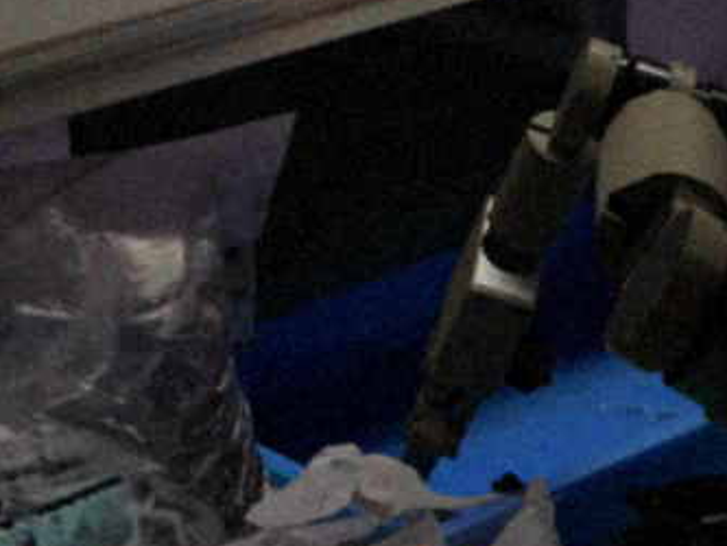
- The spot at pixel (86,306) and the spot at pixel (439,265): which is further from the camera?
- The spot at pixel (439,265).
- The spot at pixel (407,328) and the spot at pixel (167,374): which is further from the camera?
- The spot at pixel (407,328).
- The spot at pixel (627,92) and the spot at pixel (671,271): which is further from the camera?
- The spot at pixel (627,92).
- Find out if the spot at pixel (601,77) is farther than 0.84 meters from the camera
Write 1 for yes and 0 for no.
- 1
